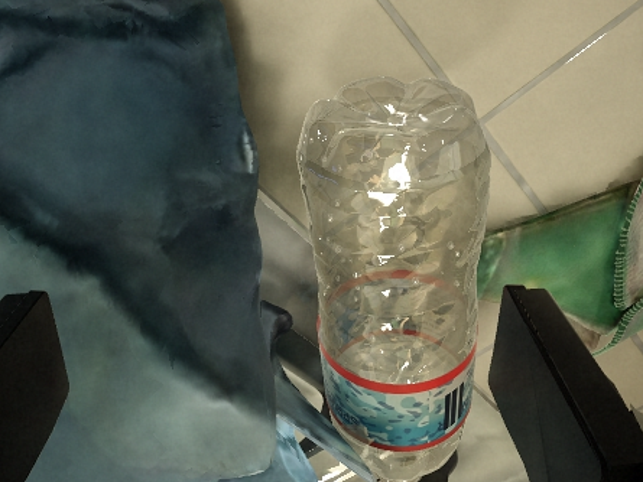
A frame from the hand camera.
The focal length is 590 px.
Tell me the distance between the camera and the clear plastic bottle at 403,248. (in inches)
6.8 inches

Where along the depth axis is the surface at 613,12, counting from the camera, in inches?
8.0 inches

Can you estimate how far the surface at 122,98 is from the clear plastic bottle at 403,248, in inches?
3.6 inches

the depth at the surface at 36,54, in inches?
6.0 inches

Camera-to-surface at 207,142 range, in inches?
7.6 inches

nearer the camera? the surface at 210,391 or the surface at 5,371
the surface at 5,371

